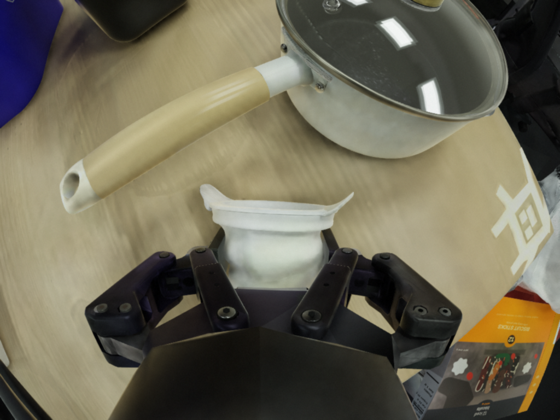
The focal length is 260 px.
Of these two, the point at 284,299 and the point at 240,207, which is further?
the point at 240,207

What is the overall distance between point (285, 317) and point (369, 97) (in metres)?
0.106

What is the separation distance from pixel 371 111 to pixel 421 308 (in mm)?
102

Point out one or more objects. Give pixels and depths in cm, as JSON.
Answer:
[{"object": "saucepan", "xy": [193, 111], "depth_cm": 11.2}]

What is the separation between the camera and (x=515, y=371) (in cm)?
29.3

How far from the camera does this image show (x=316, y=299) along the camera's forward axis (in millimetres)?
83

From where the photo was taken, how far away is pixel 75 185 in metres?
0.111

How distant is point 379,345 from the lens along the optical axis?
0.069 meters

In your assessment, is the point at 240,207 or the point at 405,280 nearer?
the point at 405,280

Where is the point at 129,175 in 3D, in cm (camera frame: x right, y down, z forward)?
(-7.2, -1.6, 11.1)

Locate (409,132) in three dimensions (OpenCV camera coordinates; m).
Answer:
(0.076, -0.046, 0.138)

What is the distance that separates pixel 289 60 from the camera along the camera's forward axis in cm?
12.6

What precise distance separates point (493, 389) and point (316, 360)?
1.809 feet

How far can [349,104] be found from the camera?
135 millimetres

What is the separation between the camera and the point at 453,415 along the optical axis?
285 mm

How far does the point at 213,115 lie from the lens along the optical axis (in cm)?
11.7

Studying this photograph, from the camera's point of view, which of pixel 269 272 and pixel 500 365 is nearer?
pixel 269 272

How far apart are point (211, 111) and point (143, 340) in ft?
0.334
